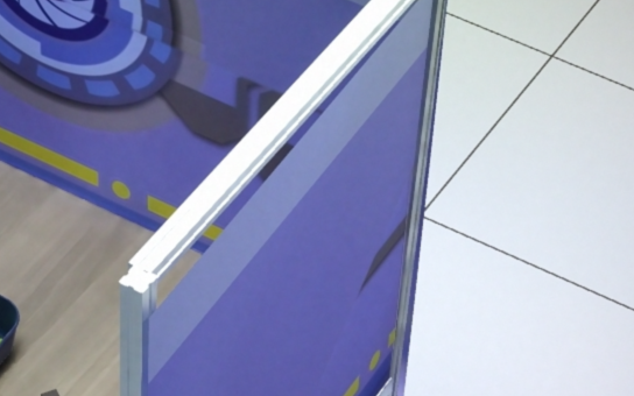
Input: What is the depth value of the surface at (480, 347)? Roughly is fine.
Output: about 5.3 m
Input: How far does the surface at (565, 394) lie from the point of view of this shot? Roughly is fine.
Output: about 5.2 m
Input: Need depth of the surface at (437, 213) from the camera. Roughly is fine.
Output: about 5.6 m
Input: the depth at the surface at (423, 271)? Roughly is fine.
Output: about 5.5 m
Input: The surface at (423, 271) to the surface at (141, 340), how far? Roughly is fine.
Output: about 2.2 m
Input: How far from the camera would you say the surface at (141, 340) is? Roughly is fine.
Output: about 3.3 m
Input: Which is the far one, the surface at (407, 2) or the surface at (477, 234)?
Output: the surface at (477, 234)
